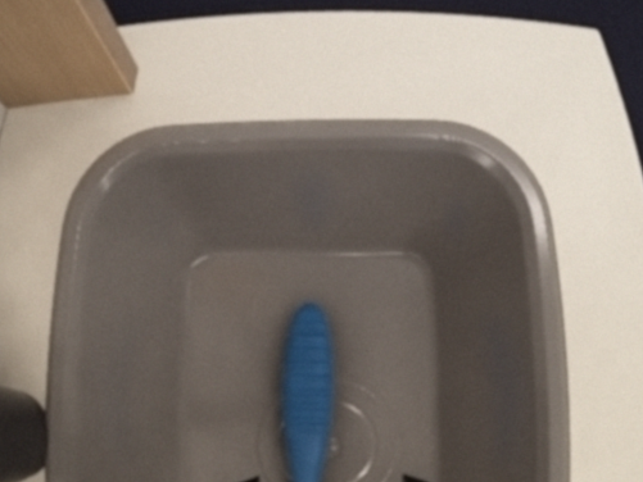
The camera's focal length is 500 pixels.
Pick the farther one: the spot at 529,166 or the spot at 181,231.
the spot at 181,231
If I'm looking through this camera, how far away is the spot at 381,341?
22.6 cm
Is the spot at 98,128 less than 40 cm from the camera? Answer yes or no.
yes
